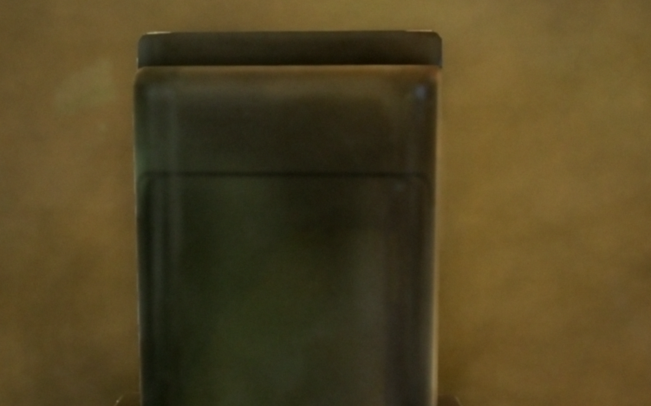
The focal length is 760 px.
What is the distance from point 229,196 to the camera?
0.12m

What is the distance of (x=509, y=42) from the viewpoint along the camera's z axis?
0.19 metres

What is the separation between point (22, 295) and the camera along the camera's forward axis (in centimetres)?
18.1

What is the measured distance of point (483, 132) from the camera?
0.19 meters

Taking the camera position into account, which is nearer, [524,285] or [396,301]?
[396,301]

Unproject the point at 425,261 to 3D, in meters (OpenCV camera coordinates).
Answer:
(0.016, 0.009, 0.122)

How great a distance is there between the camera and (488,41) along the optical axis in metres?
0.19

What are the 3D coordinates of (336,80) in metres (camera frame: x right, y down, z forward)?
(0.002, -0.019, 0.116)

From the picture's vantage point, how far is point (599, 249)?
19.4cm

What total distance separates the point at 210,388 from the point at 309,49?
0.06 meters

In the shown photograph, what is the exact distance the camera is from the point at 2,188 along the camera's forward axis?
0.594ft

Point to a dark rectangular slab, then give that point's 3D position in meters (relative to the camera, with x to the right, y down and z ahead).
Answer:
[337,161], at (0.002, -0.006, 0.117)

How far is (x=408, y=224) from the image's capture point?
0.12 m

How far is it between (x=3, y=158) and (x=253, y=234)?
92 mm

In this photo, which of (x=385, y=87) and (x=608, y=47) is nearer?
(x=385, y=87)

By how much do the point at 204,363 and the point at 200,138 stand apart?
3.6cm

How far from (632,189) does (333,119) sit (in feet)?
0.36

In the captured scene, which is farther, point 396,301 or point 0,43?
point 0,43
